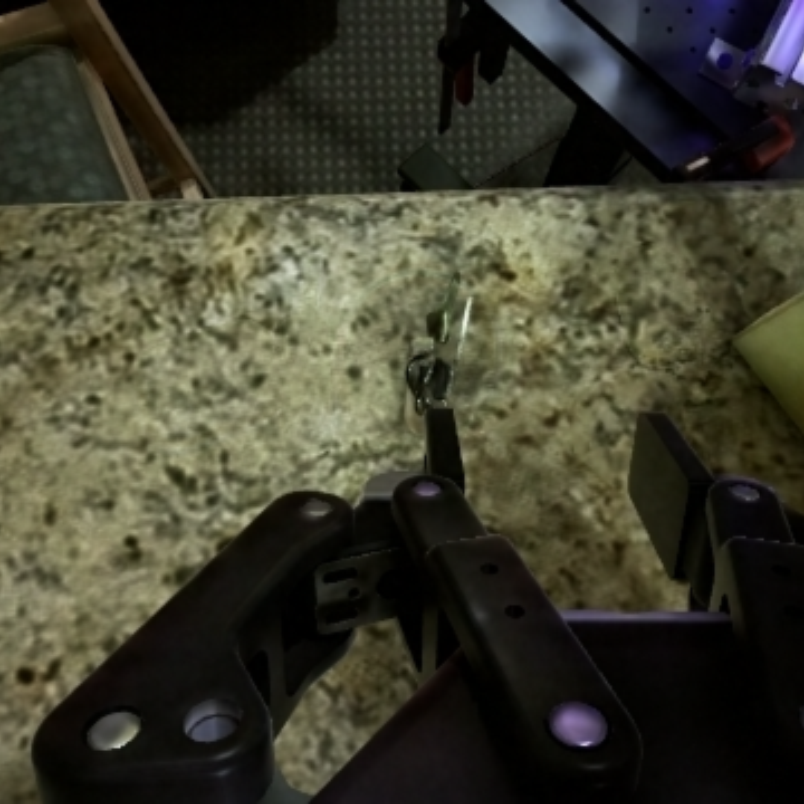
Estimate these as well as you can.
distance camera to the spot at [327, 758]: 11 inches
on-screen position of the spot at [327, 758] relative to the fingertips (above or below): Below
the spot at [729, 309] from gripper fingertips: 8 inches
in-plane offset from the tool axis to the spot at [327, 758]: Left 3 inches; down 7 inches
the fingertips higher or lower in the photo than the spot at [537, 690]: Higher
